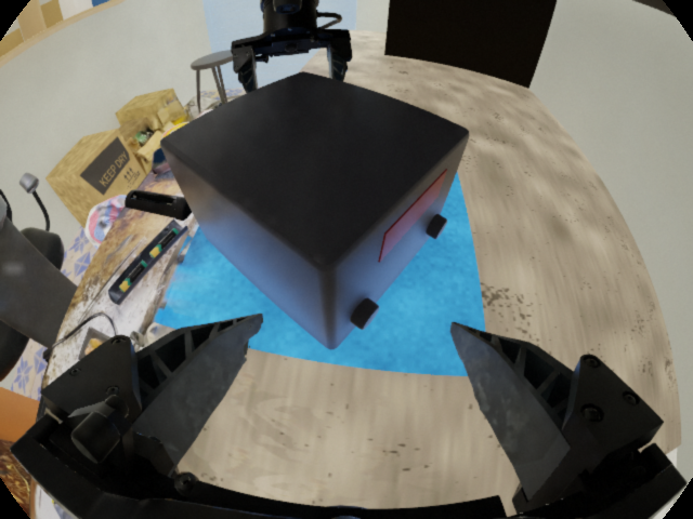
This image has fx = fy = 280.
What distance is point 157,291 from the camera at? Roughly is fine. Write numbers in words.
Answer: Ten inches.
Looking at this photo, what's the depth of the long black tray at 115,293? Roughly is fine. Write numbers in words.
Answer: Ten inches.
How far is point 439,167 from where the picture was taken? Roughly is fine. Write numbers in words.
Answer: Seven inches.
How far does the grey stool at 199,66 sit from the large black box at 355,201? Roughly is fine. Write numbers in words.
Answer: Seventy-one inches.
